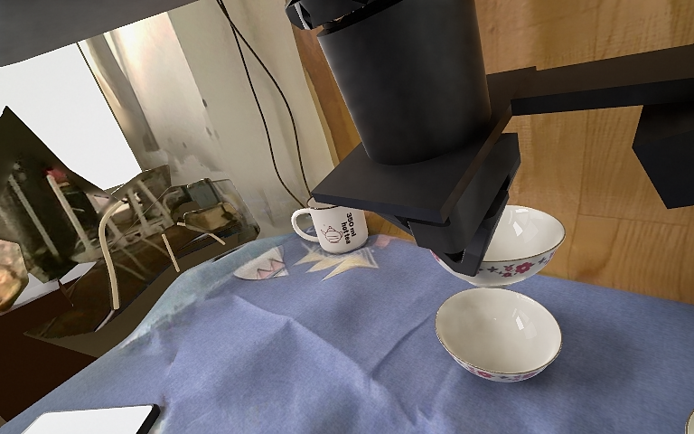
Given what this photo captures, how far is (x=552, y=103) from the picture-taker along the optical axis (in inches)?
3.68

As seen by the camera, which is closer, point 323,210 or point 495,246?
point 495,246

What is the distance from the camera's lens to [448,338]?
264 mm

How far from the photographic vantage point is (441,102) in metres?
0.11

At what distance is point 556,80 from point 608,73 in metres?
0.01

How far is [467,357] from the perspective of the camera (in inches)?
10.05

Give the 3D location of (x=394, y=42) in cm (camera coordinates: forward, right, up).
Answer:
(9.6, 1.5, 5.5)

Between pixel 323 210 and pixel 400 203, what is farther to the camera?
pixel 323 210

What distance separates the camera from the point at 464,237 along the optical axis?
0.11m

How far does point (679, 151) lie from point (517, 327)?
0.764ft

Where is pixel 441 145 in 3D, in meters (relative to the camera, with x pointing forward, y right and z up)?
(0.116, 0.036, 0.027)

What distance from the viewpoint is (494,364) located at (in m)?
0.25

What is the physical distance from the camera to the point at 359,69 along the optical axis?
4.14 inches

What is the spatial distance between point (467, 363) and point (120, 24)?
0.844 ft

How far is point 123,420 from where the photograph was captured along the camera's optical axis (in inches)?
10.90

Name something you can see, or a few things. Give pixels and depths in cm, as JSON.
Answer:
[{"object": "white mug", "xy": [350, 231], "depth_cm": 46.2}, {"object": "white floral bowl", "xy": [505, 352], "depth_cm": 25.6}]

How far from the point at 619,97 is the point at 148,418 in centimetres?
38.1

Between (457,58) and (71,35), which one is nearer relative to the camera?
(71,35)
